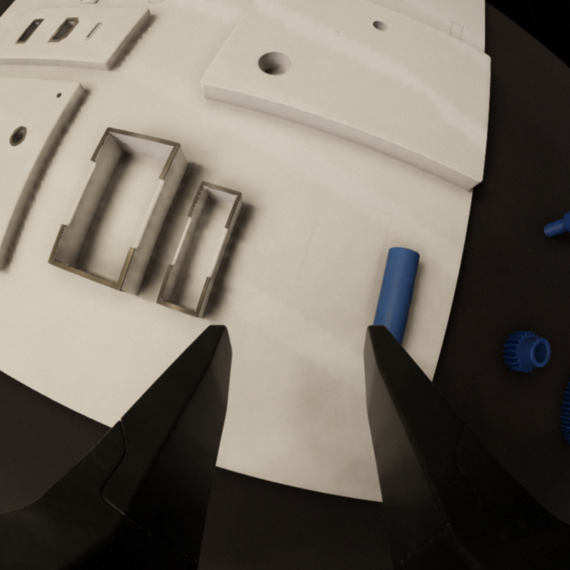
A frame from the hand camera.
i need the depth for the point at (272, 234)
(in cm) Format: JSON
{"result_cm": 15.6}

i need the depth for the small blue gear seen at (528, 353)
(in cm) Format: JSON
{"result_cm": 14.5}

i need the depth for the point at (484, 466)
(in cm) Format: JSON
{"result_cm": 4.1}

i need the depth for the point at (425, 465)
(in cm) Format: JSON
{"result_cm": 4.4}

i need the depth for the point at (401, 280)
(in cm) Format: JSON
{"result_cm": 14.3}

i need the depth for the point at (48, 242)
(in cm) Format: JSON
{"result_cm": 14.8}

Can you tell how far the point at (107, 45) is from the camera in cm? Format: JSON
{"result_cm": 15.5}

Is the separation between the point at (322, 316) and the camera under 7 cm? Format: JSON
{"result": false}

